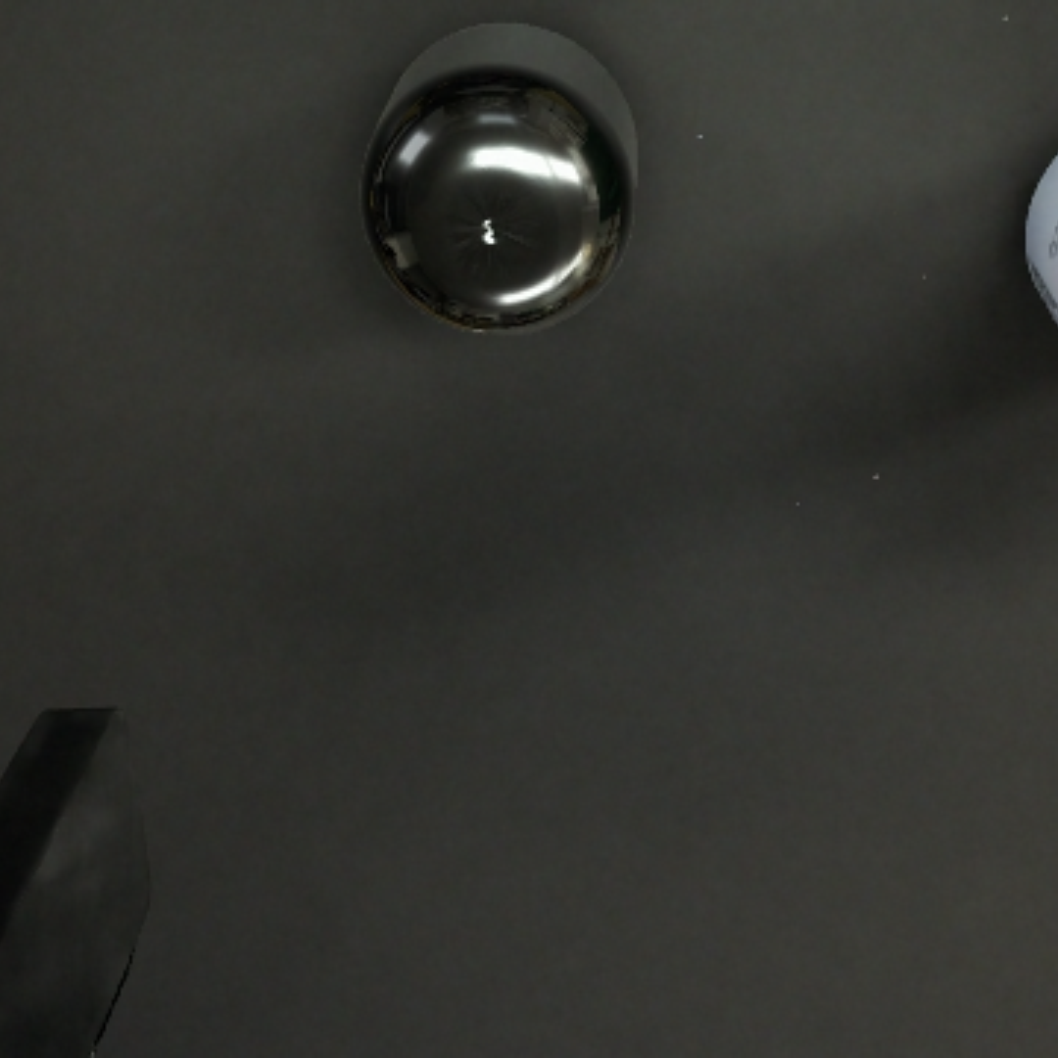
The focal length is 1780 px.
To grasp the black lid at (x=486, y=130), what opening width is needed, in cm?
Approx. 5.1 cm.

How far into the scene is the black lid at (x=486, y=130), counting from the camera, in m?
Approx. 0.315 m.

